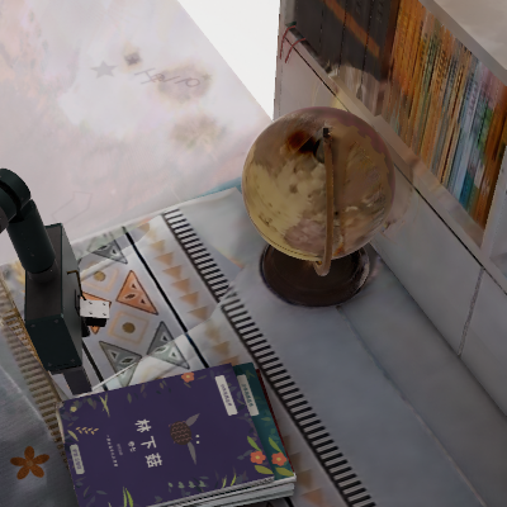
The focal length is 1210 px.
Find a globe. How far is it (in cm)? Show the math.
Pixel: (326, 193)
Edges: (242, 180), (381, 228)
Apparent size = √((381 − 242)² + (228 − 180)²) = 147 px
Actual size ≈ 18.2 cm
Depth = focal length × actual size / apparent size = 1210 × 18.2 / 147 = 149.8 cm
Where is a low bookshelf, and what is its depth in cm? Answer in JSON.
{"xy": [415, 236], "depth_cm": 156.8}
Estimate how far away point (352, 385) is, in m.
1.540
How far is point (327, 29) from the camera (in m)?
1.628
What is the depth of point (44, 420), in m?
1.533
